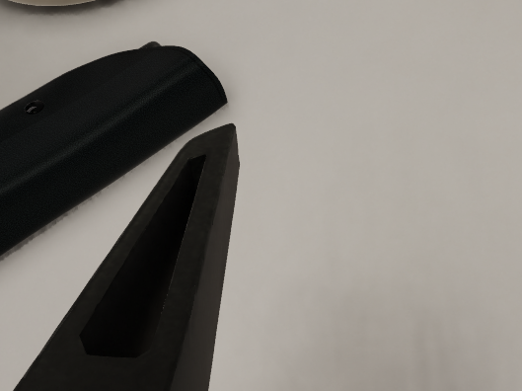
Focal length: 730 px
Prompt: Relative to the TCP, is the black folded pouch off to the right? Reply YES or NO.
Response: NO.

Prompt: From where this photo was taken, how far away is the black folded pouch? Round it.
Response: 15 inches.

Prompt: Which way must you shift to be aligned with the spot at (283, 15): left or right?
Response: Left.

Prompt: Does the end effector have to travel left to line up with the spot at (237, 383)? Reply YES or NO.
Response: YES.

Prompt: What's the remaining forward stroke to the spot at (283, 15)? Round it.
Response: 12 inches.

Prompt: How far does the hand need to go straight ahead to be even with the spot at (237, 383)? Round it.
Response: 4 inches.

